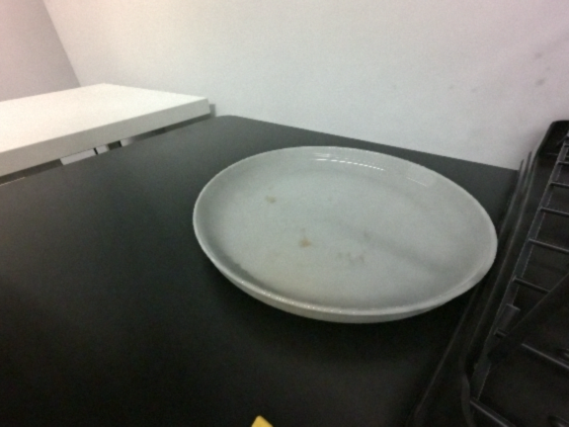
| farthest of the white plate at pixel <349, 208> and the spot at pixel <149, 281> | the white plate at pixel <349, 208> |
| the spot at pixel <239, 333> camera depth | 12.1 centimeters |
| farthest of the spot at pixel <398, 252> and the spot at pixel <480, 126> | the spot at pixel <480, 126> |
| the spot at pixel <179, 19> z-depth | 46.7 centimeters |
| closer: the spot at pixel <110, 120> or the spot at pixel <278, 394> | the spot at pixel <278, 394> |
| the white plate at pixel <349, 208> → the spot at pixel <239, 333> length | 12.3 centimeters |
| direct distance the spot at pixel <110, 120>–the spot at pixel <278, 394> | 48.0 centimeters |
